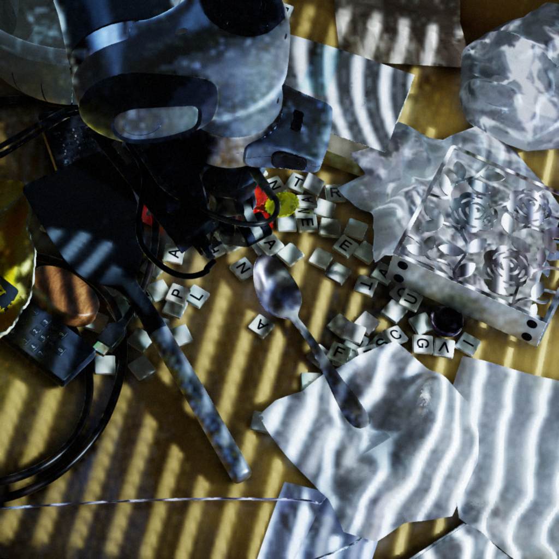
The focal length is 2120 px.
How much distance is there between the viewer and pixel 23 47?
6.180 ft

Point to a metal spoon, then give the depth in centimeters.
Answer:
(280, 298), 195.9 centimeters

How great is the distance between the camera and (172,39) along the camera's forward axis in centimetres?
167.3

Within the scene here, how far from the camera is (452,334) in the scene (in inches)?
76.87

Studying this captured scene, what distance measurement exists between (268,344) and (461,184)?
0.841 feet

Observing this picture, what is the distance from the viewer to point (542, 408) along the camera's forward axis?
6.306 feet

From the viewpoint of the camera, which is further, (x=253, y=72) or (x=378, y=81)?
(x=378, y=81)

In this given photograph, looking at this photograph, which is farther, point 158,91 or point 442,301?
point 442,301

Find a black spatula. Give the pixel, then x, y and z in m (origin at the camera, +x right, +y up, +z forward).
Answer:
(111, 254), at (-0.154, 0.023, 1.942)

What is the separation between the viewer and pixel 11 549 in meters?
1.798

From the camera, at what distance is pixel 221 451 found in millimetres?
1846

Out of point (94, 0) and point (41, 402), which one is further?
point (41, 402)

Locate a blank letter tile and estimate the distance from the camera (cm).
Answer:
(355, 330), 194.1 cm

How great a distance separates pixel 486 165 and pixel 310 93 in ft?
0.604

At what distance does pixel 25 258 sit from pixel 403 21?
48.6 centimetres

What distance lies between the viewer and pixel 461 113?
6.887 ft

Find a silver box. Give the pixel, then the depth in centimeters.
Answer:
(448, 295), 195.3 centimeters

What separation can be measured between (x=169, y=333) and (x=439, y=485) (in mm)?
274

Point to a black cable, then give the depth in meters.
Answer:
[106,337], 1.893 meters

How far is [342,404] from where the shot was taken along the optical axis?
1.904 meters

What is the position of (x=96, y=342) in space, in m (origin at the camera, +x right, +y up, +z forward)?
(-0.164, -0.056, 1.892)

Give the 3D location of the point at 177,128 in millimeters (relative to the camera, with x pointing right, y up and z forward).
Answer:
(-82, 123, 1715)
